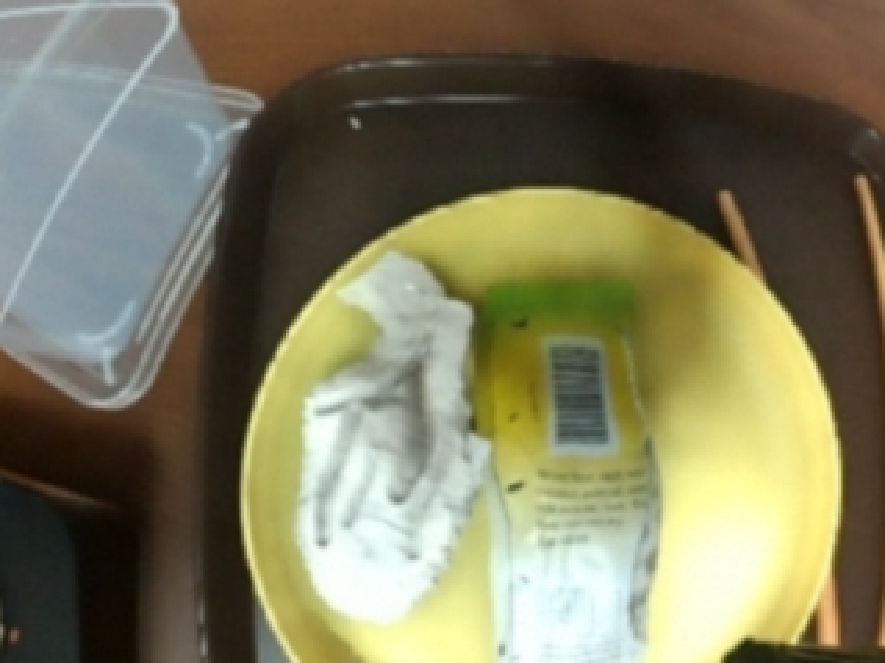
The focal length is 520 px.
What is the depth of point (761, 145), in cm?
18.1
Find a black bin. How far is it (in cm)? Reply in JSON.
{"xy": [67, 636], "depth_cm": 15.2}
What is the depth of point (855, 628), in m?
0.15
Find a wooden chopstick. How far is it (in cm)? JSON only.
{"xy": [866, 209], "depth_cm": 17.0}
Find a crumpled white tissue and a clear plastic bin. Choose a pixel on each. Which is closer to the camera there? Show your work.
Crumpled white tissue: at (364, 439), depth ≈ 14.1 cm
Clear plastic bin: at (59, 92), depth ≈ 8.7 cm
Comparison: 8.7 < 14.1
Answer: clear plastic bin
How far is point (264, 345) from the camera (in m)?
0.17
